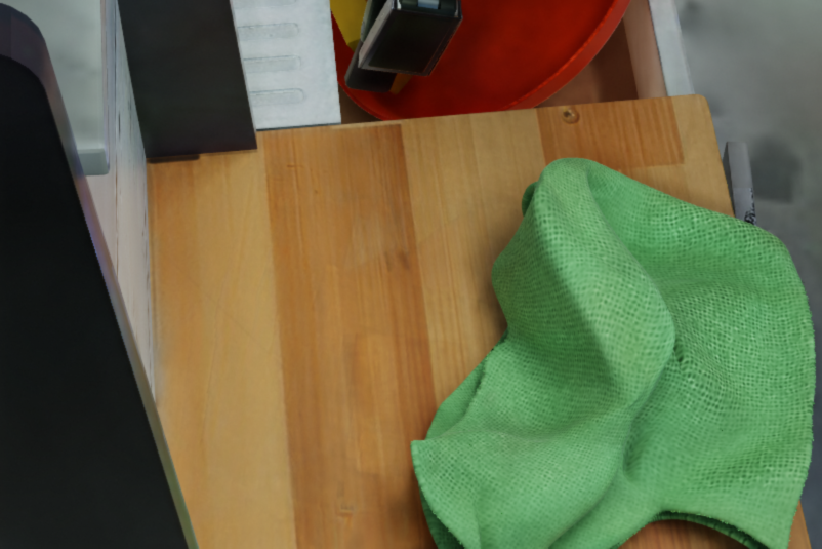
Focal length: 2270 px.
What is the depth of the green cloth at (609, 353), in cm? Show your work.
Actual size ~ 13.0 cm
Opposite edges: (487, 353), (814, 353)
Apparent size = 814 - 487 = 327 px
Distance from the camera = focal length * actual size / apparent size = 2270 * 13.0 / 327 = 90.2 cm
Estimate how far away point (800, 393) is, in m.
0.895
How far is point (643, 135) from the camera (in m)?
0.989
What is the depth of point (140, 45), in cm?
90.7
